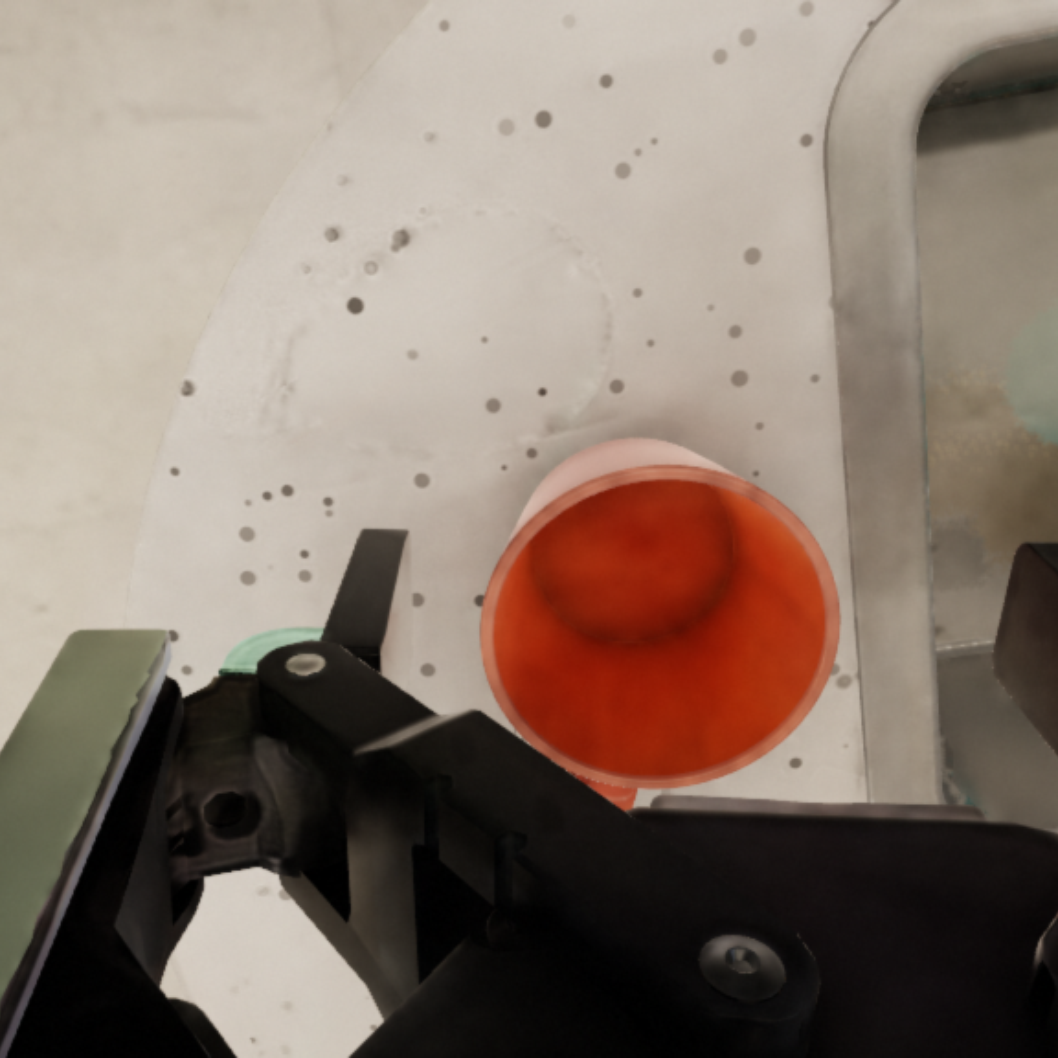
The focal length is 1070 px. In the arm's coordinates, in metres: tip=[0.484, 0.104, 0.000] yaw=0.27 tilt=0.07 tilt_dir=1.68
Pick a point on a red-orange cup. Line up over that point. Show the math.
Red-orange cup: pixel (700, 673)
Spot straight below the gripper: (656, 474)
Gap right in the image ~ 0.008 m
Gap up in the image ~ -0.035 m
Image right, in the arm's axes = (cos(yaw), sin(yaw)) = (cos(0.27), sin(0.27)) = (0.964, 0.267)
Image up, in the arm's axes = (-sin(yaw), cos(yaw)) = (-0.267, 0.964)
Move = gap right * image right + gap up * image up = 0.008 * (0.964, 0.267) + (-0.035) * (-0.267, 0.964) = (0.017, -0.032) m
Target = tip + move = (0.484, 0.104) + (0.017, -0.032) = (0.501, 0.072) m
Length of the move = sqrt(0.017**2 + (-0.032)**2) = 0.036 m
Lined up already (within 0.02 m)? 0.036 >= 0.02, so no
